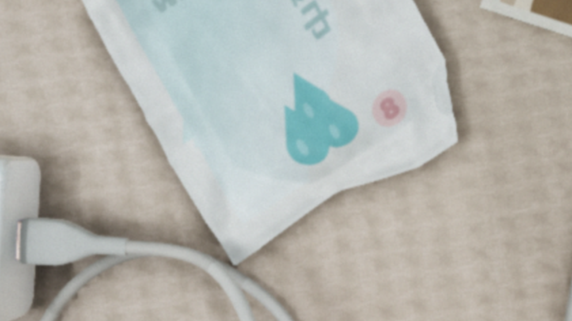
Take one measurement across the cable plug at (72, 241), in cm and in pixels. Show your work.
Real span ≈ 3.4 cm
Edges: (16, 241), (126, 241)
Span in pixels = 126 - 16 = 110 px
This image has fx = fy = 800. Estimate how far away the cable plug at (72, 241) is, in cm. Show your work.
Distance from the camera = focal length × real span / span in pixels = 800 × 3.4 / 110 = 24.7 cm
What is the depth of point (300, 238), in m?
0.27
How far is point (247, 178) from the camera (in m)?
0.26
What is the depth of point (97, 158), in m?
0.27
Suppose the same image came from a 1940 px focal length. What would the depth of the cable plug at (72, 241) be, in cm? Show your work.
Distance from the camera = focal length × real span / span in pixels = 1940 × 3.4 / 110 = 60.0 cm
